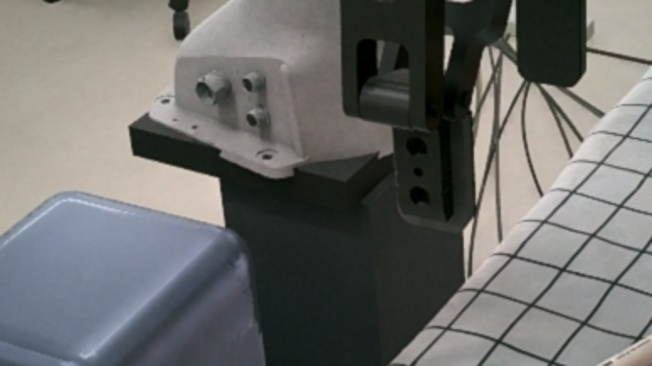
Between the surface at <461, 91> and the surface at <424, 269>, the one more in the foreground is the surface at <461, 91>.
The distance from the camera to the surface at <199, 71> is 123.0 centimetres.
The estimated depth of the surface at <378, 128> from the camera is 119.0 centimetres.
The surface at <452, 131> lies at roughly 43.6 centimetres from the camera.
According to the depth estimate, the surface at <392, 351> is 126.6 centimetres from the camera.
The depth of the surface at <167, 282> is 107.6 centimetres.
